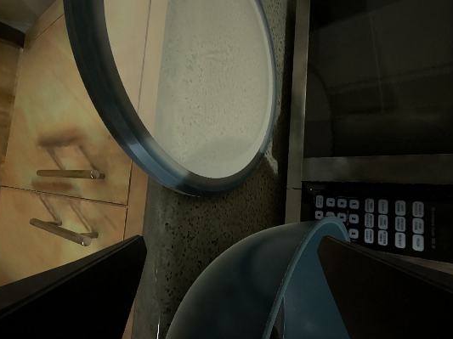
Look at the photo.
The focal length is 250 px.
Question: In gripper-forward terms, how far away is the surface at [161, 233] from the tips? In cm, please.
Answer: 8.5

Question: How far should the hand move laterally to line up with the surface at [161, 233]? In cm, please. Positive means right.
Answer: -6.0

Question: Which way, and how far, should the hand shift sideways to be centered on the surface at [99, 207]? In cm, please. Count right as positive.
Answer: -18.5

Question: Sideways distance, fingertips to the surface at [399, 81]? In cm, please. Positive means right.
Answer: 22.4

